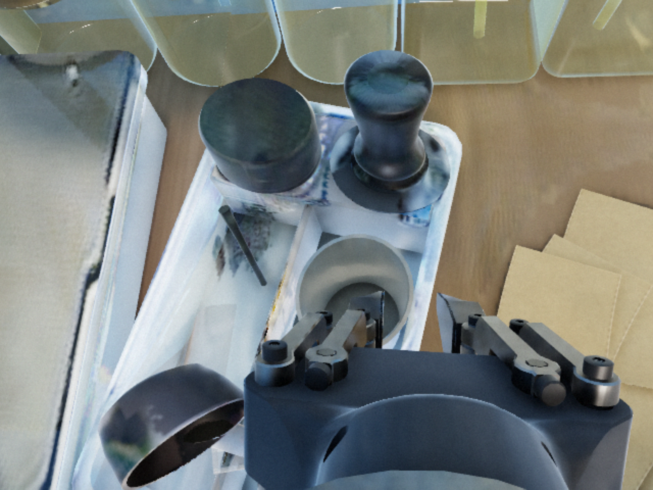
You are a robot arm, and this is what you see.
Prompt: Camera-to-black coffee leveller at (x=262, y=120) range?
Response: 0.270 m, roughly.

Prompt: How far into the scene is the black tamper at (x=413, y=178), counting from the camera?
Response: 0.271 m from the camera.

Prompt: In this image, which is closer: the point at (x=66, y=53) or the point at (x=617, y=402)?
Response: The point at (x=617, y=402), by the look of it.

